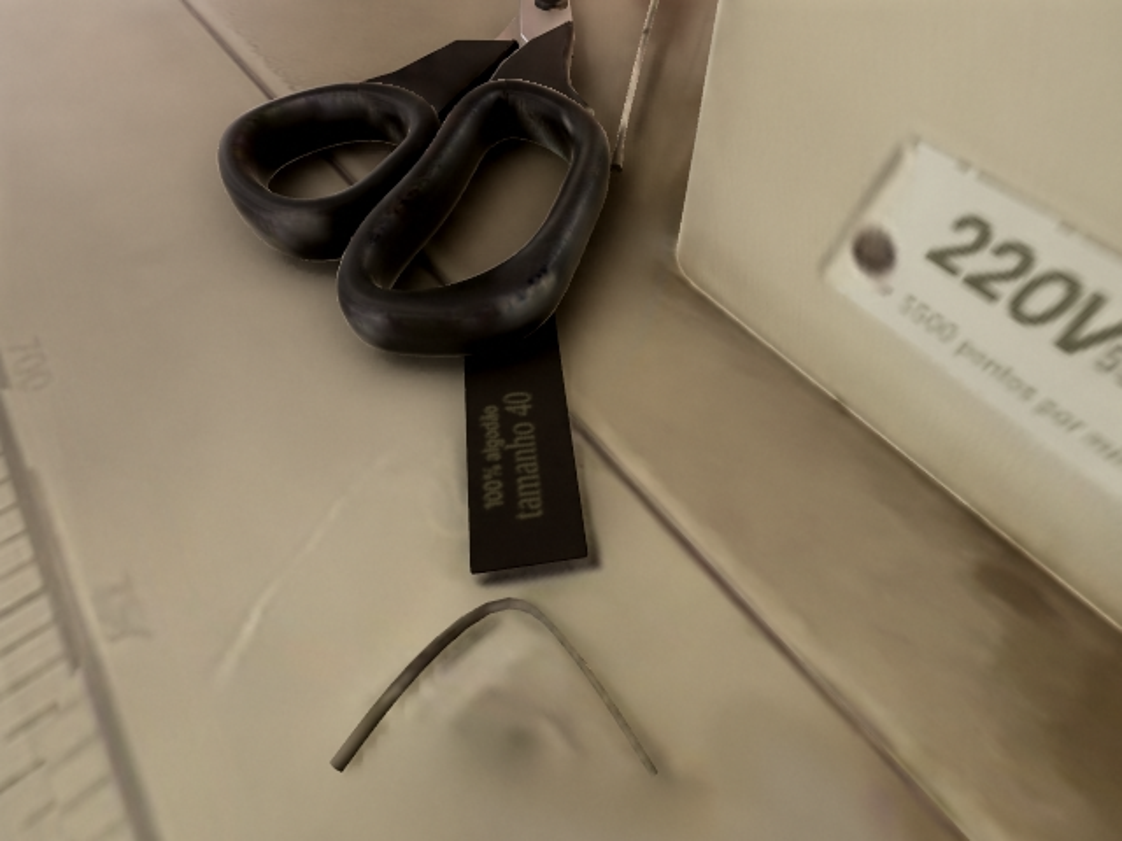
the black tag grasp width:
1.6 centimetres
the black tag vs the black handled scissors nearer camera:
The black tag
straight-line distance the black handled scissors at (430,95) to the black tag at (533,430):
8.3 centimetres
